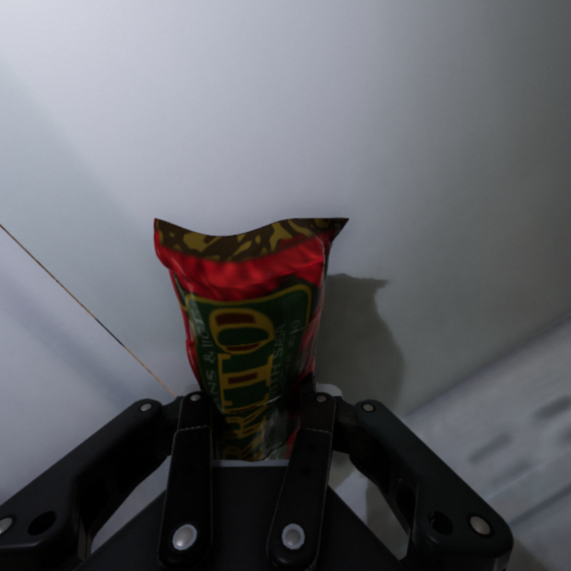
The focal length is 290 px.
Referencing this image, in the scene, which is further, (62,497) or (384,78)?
(384,78)

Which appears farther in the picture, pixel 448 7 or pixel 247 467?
pixel 448 7

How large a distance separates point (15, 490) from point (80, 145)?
0.139m

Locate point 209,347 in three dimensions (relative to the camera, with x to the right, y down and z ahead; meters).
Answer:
(-0.031, 0.025, 0.119)

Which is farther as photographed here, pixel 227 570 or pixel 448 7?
pixel 448 7

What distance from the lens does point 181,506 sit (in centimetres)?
7.6

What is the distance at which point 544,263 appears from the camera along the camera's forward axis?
201 millimetres

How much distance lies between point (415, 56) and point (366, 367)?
179 mm

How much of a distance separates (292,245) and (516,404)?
18.9 cm

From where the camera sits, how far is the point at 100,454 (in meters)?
0.096

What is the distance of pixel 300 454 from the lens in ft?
0.302

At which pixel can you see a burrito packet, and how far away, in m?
(270,305), 0.110 m

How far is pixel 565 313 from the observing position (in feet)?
0.723

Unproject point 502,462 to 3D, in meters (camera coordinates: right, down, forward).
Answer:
(0.123, 0.101, 0.168)

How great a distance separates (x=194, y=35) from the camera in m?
0.125

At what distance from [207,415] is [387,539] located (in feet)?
0.456

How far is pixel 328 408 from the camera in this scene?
0.118m

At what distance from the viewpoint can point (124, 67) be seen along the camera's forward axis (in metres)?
0.125
